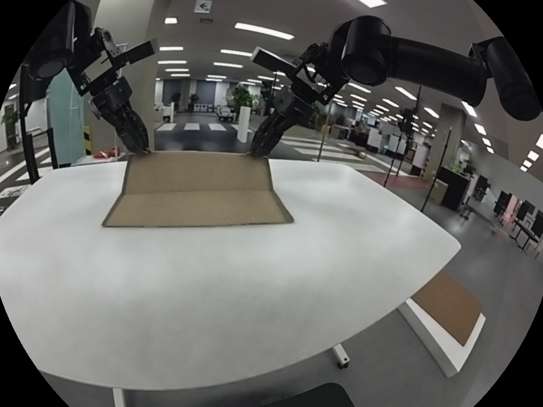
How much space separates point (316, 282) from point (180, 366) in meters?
0.187

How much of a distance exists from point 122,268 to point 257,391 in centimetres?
82.9

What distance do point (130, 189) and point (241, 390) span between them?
0.872 m

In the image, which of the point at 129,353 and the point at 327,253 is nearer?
the point at 129,353

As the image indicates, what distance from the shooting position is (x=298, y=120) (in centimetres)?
35.2

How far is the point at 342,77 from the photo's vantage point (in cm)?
28.5

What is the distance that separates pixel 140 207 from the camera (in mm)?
300

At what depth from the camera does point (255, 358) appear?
0.462 feet

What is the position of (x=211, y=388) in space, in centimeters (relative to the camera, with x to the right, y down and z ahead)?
(-25.6, 78.7, 54.8)

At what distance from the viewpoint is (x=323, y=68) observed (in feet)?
0.967

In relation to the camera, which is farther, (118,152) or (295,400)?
(118,152)

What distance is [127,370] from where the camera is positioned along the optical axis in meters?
0.095

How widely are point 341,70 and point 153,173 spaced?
1.357 ft

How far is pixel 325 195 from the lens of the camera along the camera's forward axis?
0.484 metres

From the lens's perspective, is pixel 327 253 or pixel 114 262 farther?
pixel 327 253

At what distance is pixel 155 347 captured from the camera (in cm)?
12.5

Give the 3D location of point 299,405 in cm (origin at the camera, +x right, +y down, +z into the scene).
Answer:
(8.2, 58.4, 35.2)
